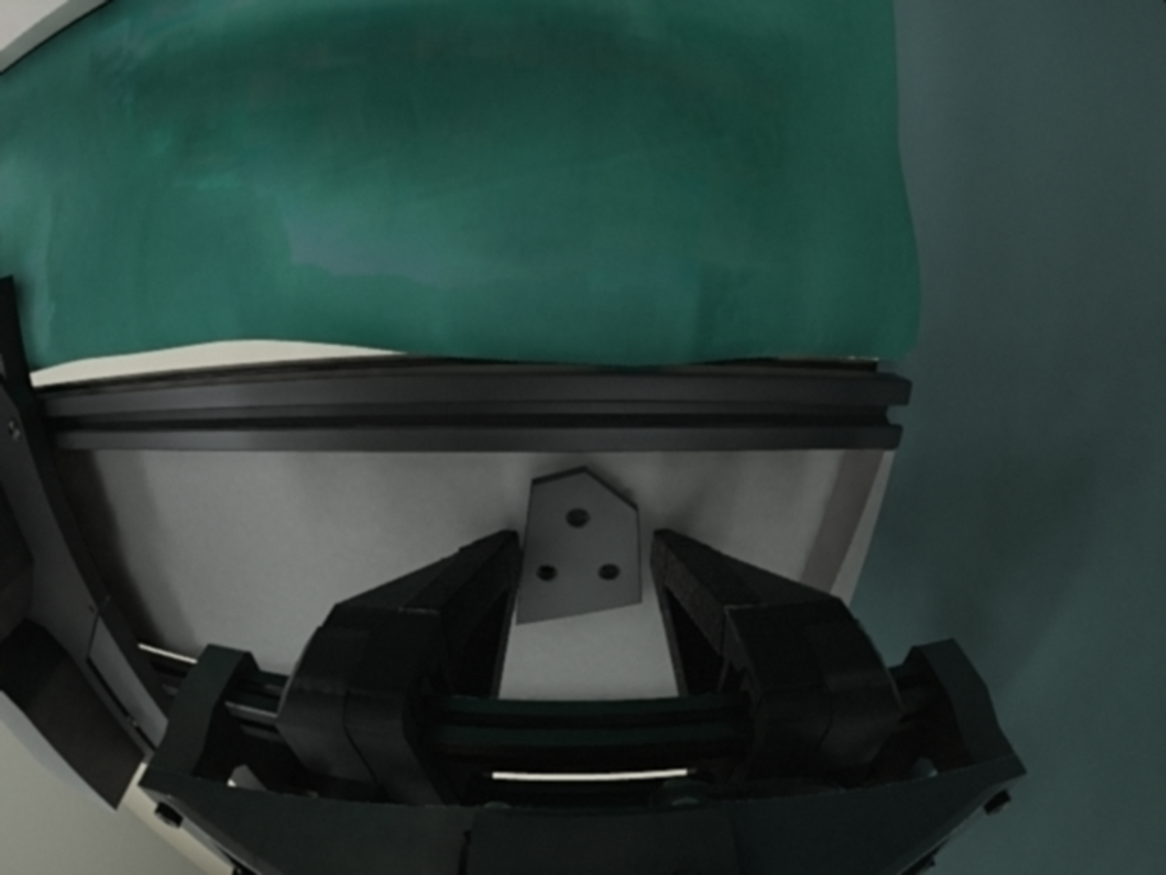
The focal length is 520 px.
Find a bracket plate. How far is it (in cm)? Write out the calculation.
Pixel: (536, 596)
Opposite edges: (524, 546), (640, 542)
Size in pixels = √((640 − 524)² + (546 − 542)²) = 116 px
True size ≈ 3.5 cm
Distance from the camera = focal length × true size / size in pixels = 520 × 3.5 / 116 = 15.7 cm
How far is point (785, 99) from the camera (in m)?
0.096
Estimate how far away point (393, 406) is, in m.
0.121
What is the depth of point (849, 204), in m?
0.102
